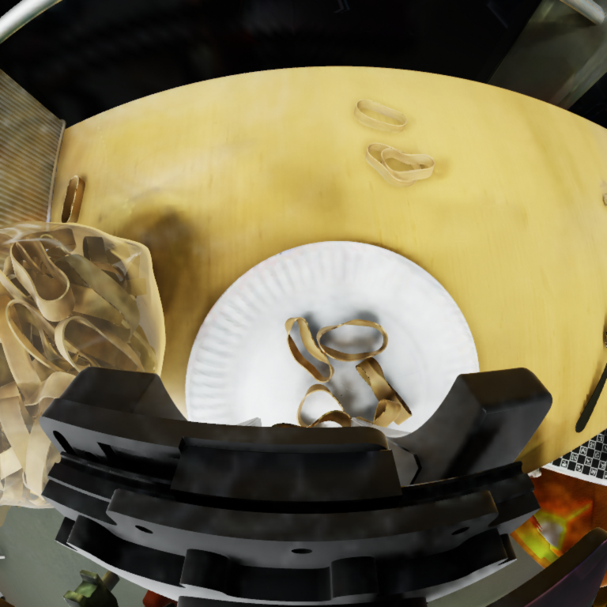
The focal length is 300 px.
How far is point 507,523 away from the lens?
1.10 inches

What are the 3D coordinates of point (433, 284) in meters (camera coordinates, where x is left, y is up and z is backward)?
(-0.100, 0.015, -0.212)

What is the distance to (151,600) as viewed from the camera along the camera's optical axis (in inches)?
7.18

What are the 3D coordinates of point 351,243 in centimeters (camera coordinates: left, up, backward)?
(-3.5, 4.5, -21.5)

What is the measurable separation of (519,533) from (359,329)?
18.64 inches

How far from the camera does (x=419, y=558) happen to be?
0.101ft

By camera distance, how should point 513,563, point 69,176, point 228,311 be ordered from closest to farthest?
point 228,311
point 69,176
point 513,563

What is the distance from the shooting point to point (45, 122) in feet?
0.689

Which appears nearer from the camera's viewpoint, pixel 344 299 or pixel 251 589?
pixel 251 589

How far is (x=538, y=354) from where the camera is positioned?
0.713 feet

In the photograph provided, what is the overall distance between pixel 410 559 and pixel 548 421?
0.303 metres

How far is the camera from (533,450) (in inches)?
8.12

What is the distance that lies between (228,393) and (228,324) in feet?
0.168

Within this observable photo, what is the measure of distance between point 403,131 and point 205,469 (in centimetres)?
30.1

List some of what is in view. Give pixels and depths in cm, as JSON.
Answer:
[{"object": "oval rubber band", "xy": [335, 352], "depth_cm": 20.7}, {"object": "black spoon", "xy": [593, 401], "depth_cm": 20.2}]

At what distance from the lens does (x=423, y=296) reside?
0.698 ft

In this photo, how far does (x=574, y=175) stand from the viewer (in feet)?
0.794

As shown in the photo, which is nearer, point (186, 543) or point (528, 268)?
point (186, 543)
